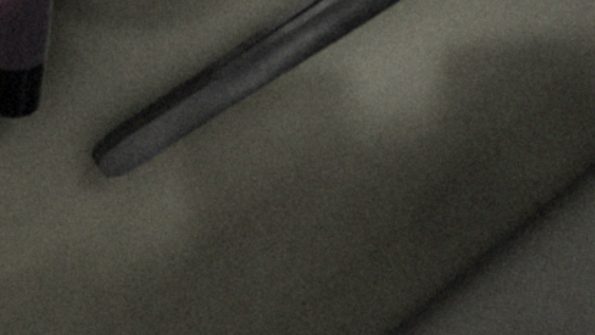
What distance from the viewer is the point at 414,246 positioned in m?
0.237

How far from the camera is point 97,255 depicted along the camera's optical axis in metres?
0.194

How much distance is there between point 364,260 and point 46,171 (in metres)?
0.080

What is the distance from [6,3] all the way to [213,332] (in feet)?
0.327

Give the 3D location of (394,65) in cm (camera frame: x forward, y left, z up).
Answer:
(20.0, -1.8, 1.9)

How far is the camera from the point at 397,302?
9.72 inches

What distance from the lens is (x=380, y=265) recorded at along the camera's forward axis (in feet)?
0.772

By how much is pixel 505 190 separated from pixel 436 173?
23mm

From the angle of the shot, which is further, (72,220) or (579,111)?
(579,111)

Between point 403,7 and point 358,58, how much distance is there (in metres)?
0.012

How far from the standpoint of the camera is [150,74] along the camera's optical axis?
0.175 metres

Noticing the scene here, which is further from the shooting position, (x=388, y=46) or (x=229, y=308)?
(x=229, y=308)

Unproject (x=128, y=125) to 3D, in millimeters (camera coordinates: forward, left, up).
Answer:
(176, 28, 7)

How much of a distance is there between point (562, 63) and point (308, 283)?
2.73 inches

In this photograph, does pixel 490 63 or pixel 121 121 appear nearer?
pixel 121 121

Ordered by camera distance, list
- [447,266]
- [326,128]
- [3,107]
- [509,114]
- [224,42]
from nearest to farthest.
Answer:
[3,107] → [224,42] → [326,128] → [509,114] → [447,266]

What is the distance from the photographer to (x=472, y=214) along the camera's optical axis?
23.9 cm

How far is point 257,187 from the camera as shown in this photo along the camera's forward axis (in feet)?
0.666

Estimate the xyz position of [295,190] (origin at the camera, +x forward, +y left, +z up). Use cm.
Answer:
(20.8, 0.0, -0.4)

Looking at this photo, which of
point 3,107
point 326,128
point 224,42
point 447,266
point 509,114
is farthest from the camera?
point 447,266

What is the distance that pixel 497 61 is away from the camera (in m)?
0.212

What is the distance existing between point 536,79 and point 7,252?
11.0 centimetres

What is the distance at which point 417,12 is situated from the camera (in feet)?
0.637
